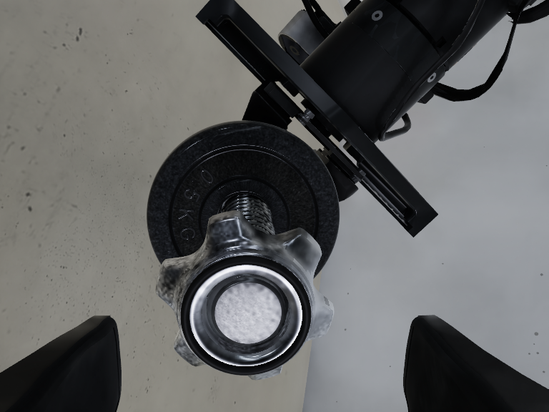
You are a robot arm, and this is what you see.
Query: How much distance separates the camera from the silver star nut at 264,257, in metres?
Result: Somewhere near 0.139 metres.
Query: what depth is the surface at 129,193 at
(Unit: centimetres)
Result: Approximately 42.5 centimetres.
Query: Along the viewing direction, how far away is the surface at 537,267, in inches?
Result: Around 24.2 inches.
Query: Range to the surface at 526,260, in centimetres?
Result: Roughly 62.7 centimetres.
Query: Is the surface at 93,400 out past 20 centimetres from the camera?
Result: no
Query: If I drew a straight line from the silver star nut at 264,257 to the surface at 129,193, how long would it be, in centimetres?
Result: The distance is about 31.2 centimetres.
